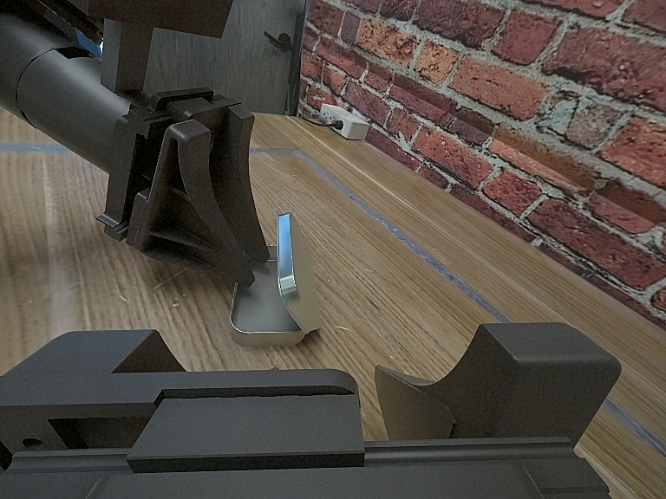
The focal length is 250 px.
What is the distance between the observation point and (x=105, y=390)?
0.119ft

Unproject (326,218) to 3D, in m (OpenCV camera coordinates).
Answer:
(-0.009, -0.043, 0.348)

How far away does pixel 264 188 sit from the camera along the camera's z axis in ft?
1.19

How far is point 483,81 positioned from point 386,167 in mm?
233

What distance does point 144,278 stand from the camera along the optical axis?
0.672 feet

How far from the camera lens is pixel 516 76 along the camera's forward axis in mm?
428

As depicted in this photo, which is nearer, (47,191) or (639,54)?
(47,191)

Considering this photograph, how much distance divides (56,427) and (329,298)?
0.21m

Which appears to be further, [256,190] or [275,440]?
[256,190]

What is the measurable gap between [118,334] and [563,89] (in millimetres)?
590

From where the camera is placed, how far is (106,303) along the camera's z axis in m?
0.18

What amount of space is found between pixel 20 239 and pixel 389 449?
0.31m

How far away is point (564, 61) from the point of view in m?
0.38

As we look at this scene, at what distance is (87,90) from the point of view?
133 mm

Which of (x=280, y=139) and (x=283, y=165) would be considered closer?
(x=283, y=165)

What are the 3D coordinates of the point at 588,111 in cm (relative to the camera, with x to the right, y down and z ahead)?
(38.5, -20.8, 37.3)

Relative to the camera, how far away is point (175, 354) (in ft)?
0.56

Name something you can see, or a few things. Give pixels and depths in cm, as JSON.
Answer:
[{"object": "white power strip", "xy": [333, 121], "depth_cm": 67.9}]
